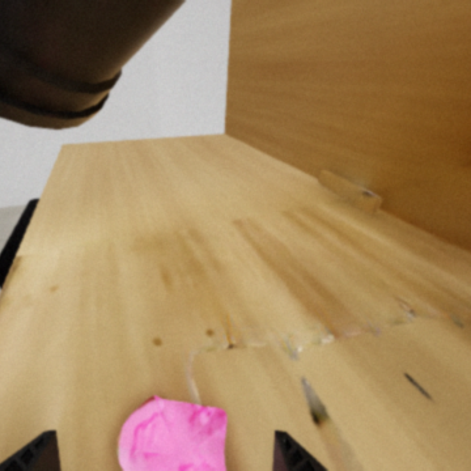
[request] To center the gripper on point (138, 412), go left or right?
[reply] left
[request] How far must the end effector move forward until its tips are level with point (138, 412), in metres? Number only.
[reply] 0.021
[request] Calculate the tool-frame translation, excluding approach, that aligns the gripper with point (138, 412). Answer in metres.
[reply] left by 0.021 and down by 0.014
